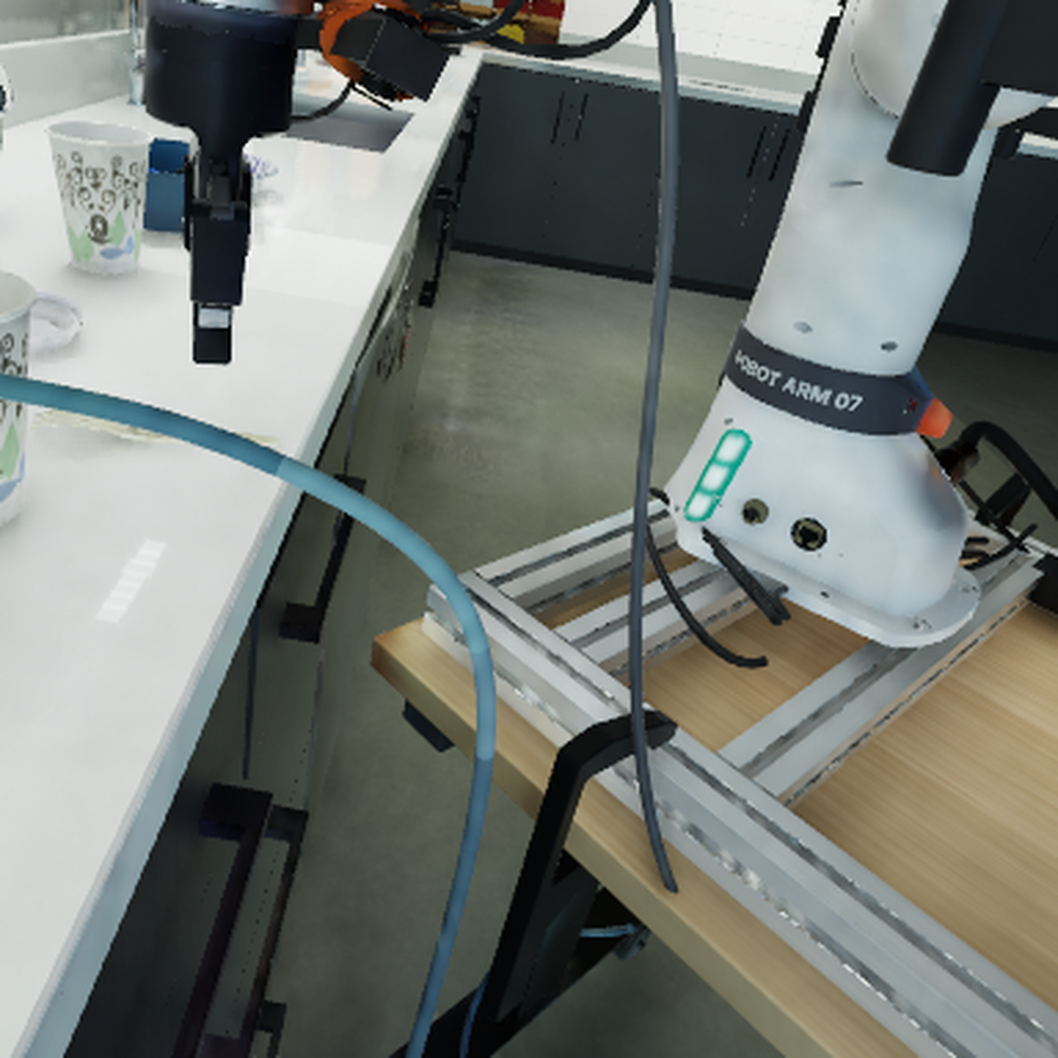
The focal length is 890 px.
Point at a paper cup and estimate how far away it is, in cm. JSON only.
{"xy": [86, 174], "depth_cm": 74.3}
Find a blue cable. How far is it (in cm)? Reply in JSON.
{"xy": [480, 659], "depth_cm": 35.9}
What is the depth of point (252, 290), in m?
0.82
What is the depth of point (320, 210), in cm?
110.6
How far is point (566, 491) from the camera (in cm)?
245.4
